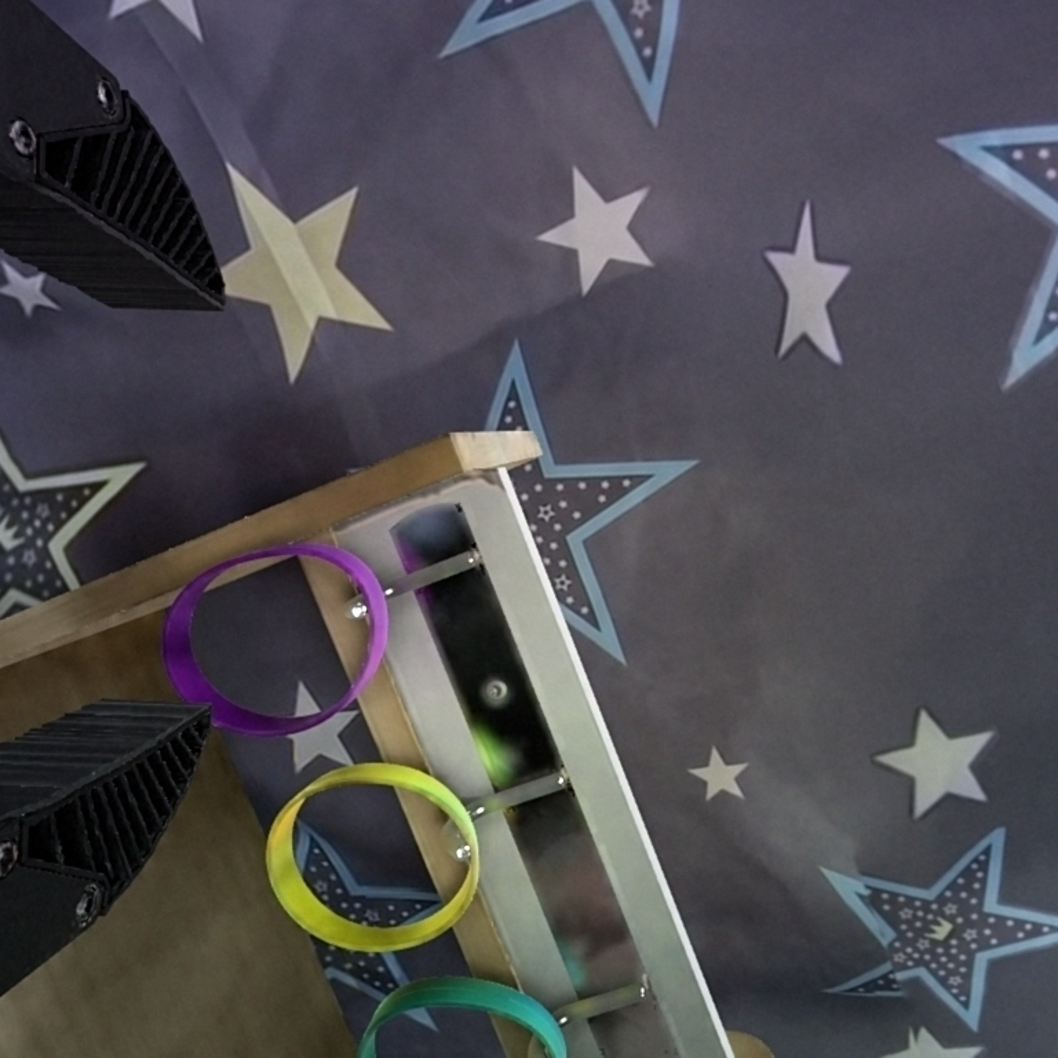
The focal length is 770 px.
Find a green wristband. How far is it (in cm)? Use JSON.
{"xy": [419, 995], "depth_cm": 25.6}
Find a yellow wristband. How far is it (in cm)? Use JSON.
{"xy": [351, 936], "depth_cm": 25.7}
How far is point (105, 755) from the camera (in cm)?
13.8
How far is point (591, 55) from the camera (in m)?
0.394
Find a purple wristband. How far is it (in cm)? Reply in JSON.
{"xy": [181, 650], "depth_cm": 24.9}
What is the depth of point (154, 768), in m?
0.151
